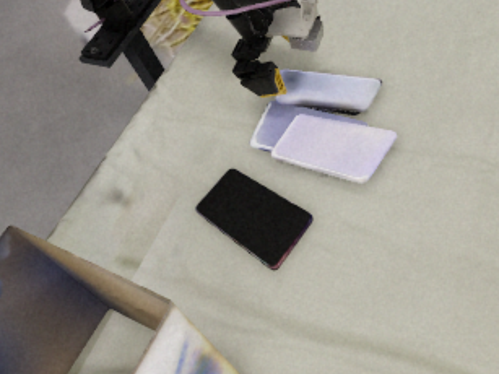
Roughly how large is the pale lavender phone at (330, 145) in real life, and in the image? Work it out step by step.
Real size ≈ 16.0 cm
Opposite edges: (283, 134), (383, 159)
Size in the image = √((383 − 283)² + (159 − 134)²) = 103 px
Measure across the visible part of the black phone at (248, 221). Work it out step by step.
Real size ≈ 9.2 cm
Opposite edges: (234, 241), (272, 190)
Size in the image = √((272 − 234)² + (241 − 190)²) = 64 px
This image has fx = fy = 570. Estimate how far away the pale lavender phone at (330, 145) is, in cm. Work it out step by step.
Depth = focal length × real size / size in the image = 570 × 16.0 / 103 = 88.5 cm
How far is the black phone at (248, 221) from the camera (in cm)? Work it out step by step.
Depth = focal length × real size / size in the image = 570 × 9.2 / 64 = 81.9 cm
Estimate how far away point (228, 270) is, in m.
0.770
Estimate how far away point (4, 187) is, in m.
1.638
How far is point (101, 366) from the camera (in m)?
0.729
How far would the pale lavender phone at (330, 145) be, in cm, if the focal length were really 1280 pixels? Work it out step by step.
Depth = focal length × real size / size in the image = 1280 × 16.0 / 103 = 198.8 cm
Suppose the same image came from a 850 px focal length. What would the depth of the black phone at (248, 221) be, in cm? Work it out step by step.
Depth = focal length × real size / size in the image = 850 × 9.2 / 64 = 122.2 cm
